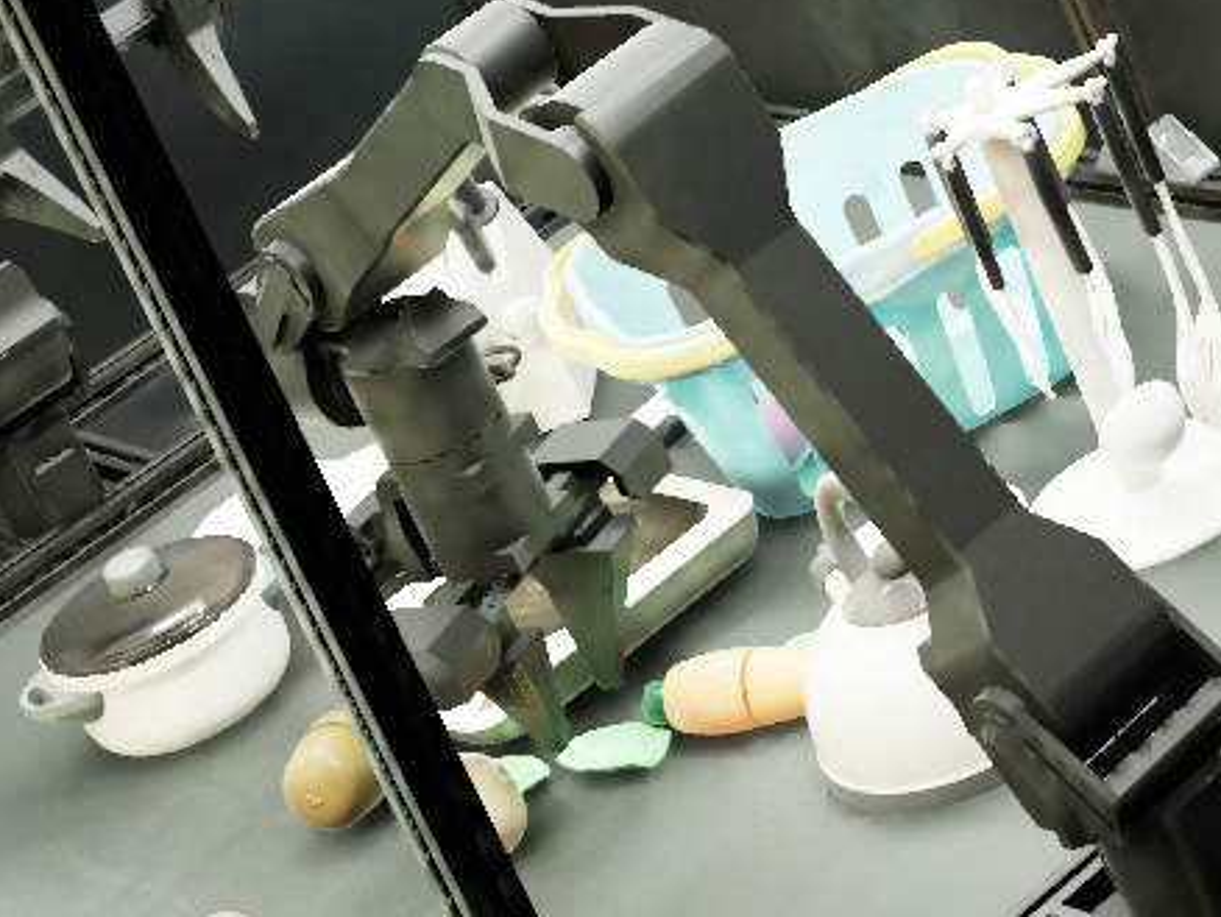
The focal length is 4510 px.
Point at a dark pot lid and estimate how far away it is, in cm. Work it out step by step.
Position in the image: (96, 631)
Edges: (39, 654), (253, 547)
Size in the image = √((253 − 39)² + (654 − 547)²) = 239 px
Actual size ≈ 11.4 cm
Depth = focal length × actual size / size in the image = 4510 × 11.4 / 239 = 215.1 cm
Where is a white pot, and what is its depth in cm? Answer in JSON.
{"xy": [193, 670], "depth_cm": 216.0}
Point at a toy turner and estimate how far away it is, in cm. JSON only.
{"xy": [1216, 369], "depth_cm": 204.4}
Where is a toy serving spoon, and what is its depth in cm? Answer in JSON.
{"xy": [1202, 405], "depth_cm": 200.1}
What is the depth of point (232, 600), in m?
2.167
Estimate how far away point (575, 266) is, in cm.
220.1
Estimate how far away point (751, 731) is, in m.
1.995
